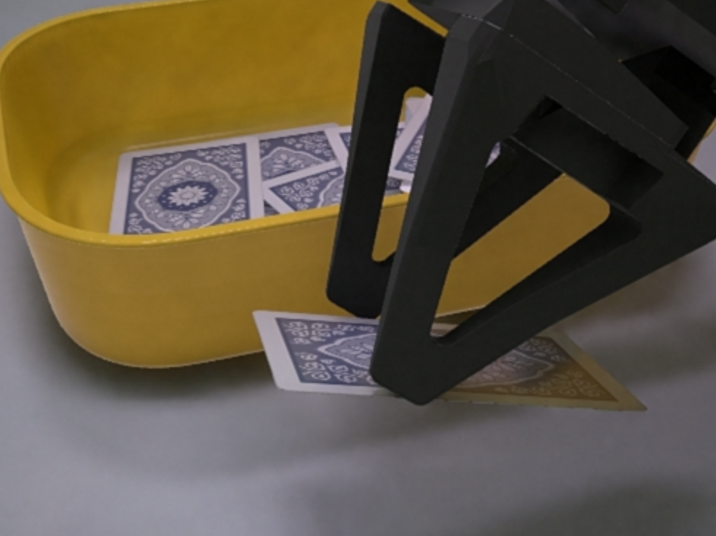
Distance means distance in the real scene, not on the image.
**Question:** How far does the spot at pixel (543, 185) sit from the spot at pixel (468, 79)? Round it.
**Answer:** ~4 inches

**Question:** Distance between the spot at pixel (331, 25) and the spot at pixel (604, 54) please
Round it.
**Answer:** ~11 inches

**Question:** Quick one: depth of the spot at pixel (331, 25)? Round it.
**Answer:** ~19 inches

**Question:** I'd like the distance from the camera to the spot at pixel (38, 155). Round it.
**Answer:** ~17 inches

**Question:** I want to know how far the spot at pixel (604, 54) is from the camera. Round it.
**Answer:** ~9 inches

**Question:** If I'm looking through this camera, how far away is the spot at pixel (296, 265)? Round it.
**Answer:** ~14 inches

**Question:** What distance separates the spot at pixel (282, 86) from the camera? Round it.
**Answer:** ~19 inches

